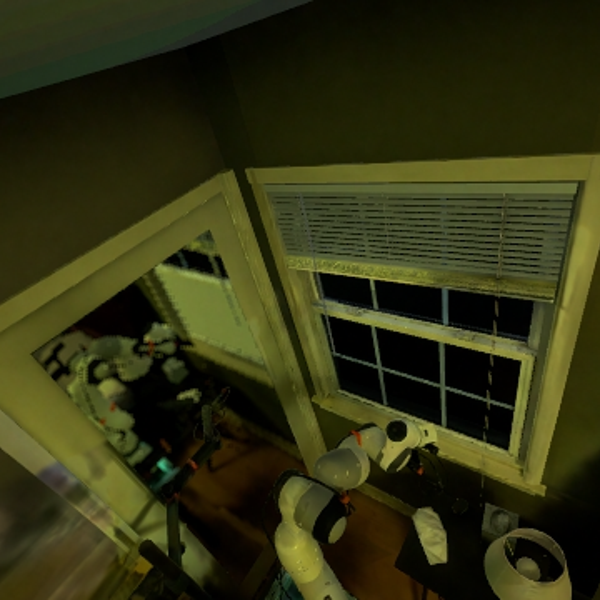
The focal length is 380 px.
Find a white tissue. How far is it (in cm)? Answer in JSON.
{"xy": [429, 519], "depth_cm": 157.2}
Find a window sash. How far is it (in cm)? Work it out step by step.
Pixel: (382, 355)
Opposite edges: (323, 350), (528, 404)
Span in pixels = √((528 − 323)² + (404 − 350)²) = 212 px
Physical span ≈ 82.7 cm
Distance from the camera = focal length × physical span ÷ span in pixels = 380 × 82.7 ÷ 212 = 148.2 cm
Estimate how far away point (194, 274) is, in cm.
134.6
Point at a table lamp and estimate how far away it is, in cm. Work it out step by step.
Pixel: (510, 585)
Opposite edges: (485, 564), (566, 564)
Span in pixels = 566 − 485 = 81 px
Physical span ≈ 23.9 cm
Distance from the camera = focal length × physical span ÷ span in pixels = 380 × 23.9 ÷ 81 = 112.1 cm
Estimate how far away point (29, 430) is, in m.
1.017
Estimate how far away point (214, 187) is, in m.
1.323
